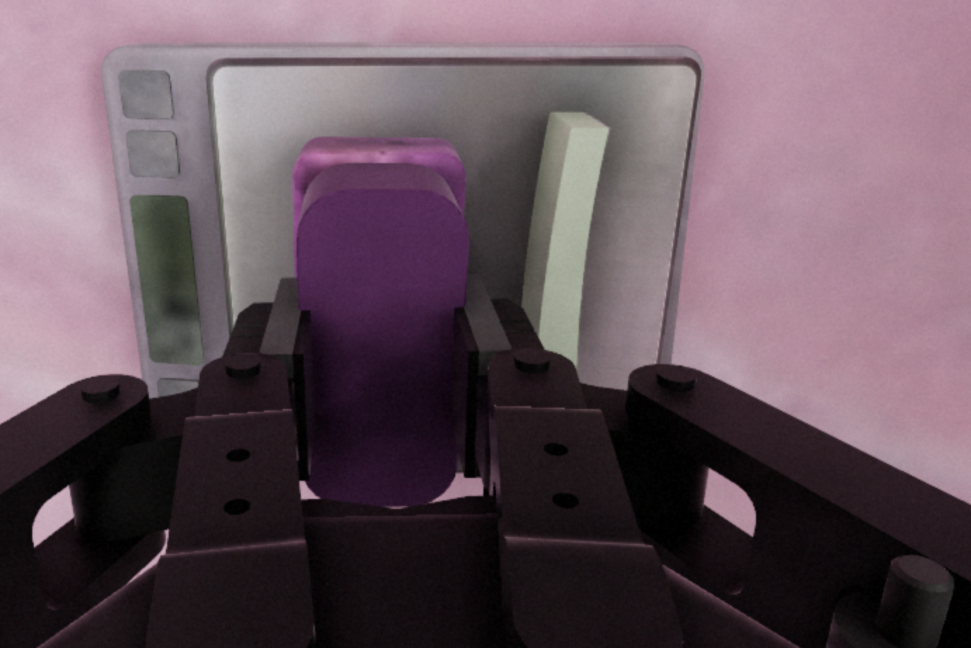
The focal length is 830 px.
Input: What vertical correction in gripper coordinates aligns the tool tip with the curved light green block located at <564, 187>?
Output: Up 2.5 centimetres.
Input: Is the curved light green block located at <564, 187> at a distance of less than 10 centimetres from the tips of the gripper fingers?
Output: Yes.
